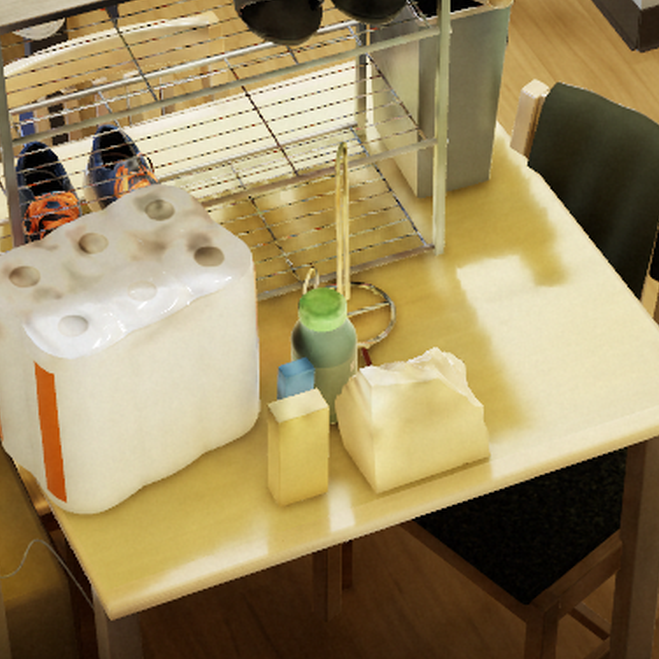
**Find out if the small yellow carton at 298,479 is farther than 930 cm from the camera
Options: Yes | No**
No

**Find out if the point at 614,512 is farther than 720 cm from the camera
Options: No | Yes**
No

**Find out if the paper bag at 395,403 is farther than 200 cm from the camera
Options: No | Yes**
Yes

